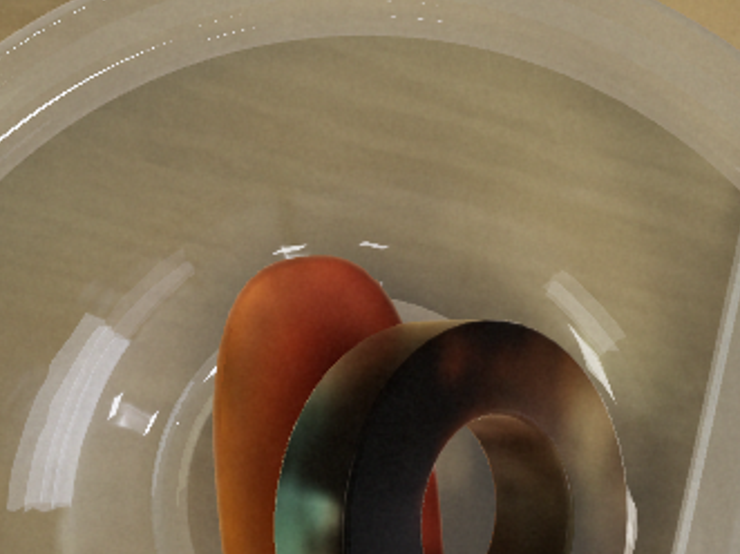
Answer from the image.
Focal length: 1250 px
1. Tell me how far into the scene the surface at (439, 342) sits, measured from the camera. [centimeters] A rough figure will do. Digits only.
20
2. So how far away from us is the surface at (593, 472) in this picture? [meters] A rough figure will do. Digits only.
0.22
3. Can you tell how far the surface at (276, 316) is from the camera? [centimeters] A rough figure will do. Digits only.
22
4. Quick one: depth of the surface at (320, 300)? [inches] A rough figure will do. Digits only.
9
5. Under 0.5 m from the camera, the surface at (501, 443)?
Yes
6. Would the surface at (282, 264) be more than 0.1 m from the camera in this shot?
Yes
